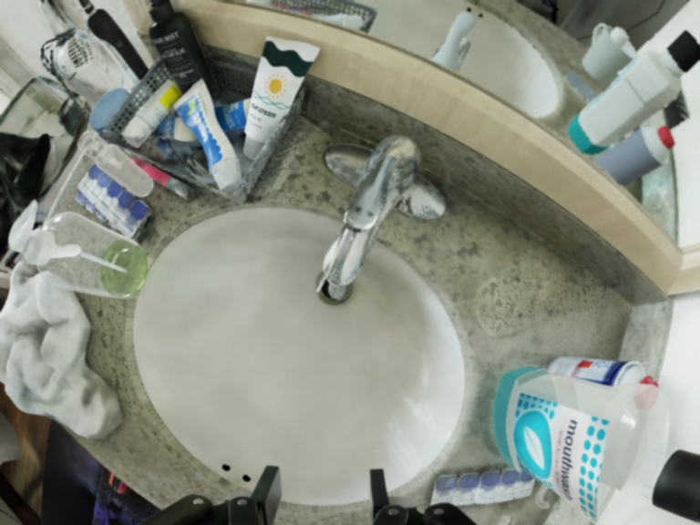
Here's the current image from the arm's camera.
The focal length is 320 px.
Of the two, the mouthwash bottle at (538, 415) and pixel (292, 456), the farther is pixel (292, 456).
From the viewpoint of this photo, the tap at (400, 154) is 0.247 m away.
The depth of the dark bottle at (170, 36) is 0.253 m.
In this photo, of pixel (157, 460) and pixel (178, 334), the more distant one is pixel (178, 334).
Measured from the camera, pixel (694, 159) is 0.139 m away.
Pixel (478, 231) is at a depth of 0.362 m.
Between pixel (185, 429) and pixel (291, 517), the more distant from the lens is pixel (185, 429).
